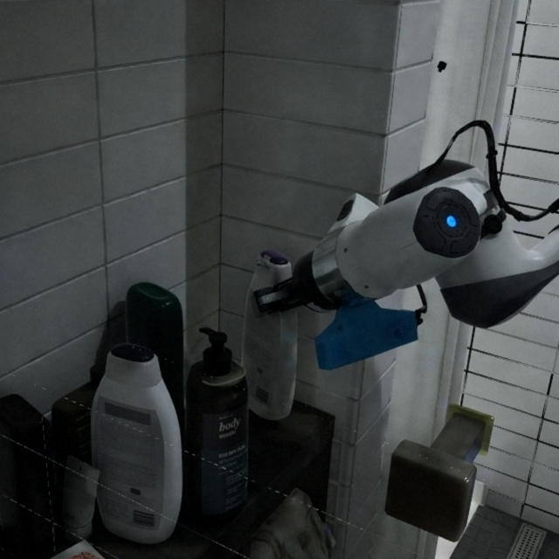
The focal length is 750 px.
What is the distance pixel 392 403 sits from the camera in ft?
4.35

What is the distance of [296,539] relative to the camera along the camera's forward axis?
3.289 ft

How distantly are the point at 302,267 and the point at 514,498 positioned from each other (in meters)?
1.67

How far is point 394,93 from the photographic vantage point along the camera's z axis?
88.2 centimetres

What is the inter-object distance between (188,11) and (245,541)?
639mm

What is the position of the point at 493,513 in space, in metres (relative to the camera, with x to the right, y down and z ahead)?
(0.641, 0.702, 2.254)

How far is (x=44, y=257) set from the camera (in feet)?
2.60

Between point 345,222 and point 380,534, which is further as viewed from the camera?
point 380,534

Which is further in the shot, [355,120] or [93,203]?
[355,120]

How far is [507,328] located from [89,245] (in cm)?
149.4

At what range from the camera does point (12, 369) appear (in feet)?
2.60

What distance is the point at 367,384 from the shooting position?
3.468ft

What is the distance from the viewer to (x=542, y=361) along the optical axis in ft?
6.71

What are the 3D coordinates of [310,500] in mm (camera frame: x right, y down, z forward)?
(44, 315, 1066)

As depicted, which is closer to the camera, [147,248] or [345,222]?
[345,222]

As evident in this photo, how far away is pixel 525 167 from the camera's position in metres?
1.90

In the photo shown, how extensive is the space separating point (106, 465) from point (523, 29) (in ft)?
4.89
